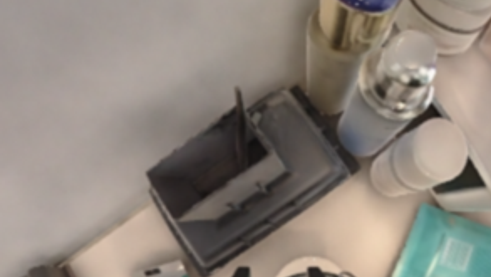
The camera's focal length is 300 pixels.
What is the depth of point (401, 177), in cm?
18.7
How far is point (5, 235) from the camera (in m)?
0.16
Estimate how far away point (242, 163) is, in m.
0.20
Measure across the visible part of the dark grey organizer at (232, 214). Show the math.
Real span: about 17.1 cm
Edges: (169, 229), (325, 119)
Apparent span = sqrt((325 - 169)^2 + (229 - 119)^2) = 191 px
